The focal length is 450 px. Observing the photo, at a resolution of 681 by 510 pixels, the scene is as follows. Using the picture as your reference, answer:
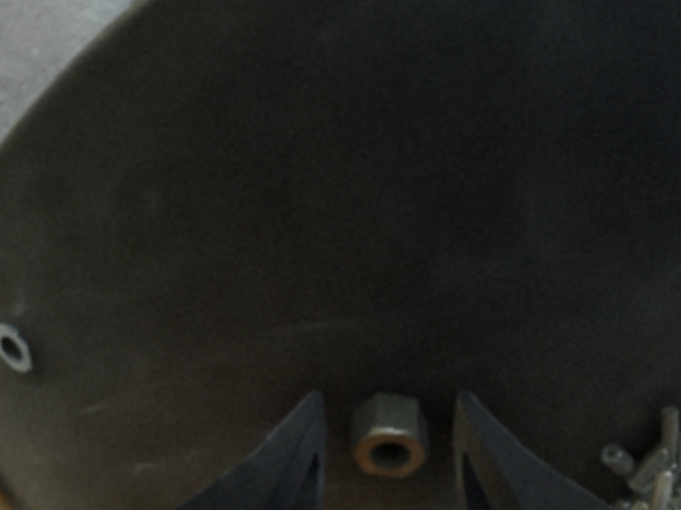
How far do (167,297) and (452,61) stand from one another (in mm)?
81

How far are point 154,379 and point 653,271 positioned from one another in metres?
0.131

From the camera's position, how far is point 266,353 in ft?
0.345

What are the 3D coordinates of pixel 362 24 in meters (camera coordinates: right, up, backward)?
(0.003, 0.041, -0.073)

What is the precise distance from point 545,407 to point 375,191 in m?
0.074

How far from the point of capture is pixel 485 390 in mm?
104

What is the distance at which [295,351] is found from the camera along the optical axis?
10.4 cm

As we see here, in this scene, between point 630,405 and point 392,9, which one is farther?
point 630,405

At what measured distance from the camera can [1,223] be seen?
9.9 centimetres

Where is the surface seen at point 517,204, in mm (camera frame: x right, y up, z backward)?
(35, 10, -84)

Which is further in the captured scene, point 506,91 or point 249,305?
point 249,305

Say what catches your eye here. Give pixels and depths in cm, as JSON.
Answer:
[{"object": "large nut", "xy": [388, 415], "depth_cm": 9.8}]

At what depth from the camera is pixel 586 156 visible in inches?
3.06

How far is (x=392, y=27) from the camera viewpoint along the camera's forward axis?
0.238 feet

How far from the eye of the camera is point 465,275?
0.300 feet

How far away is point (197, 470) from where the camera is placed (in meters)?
0.130

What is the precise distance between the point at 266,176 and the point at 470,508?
83 millimetres
